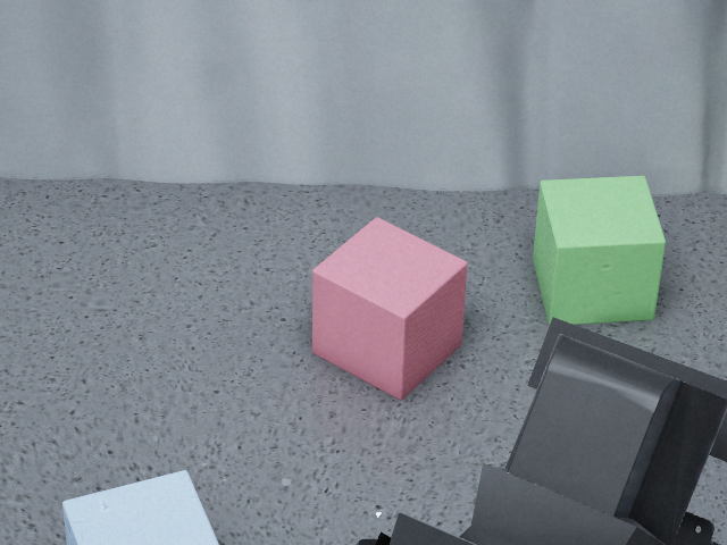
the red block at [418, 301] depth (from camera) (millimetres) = 1009
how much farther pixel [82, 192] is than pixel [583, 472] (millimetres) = 525
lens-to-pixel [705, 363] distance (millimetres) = 1060
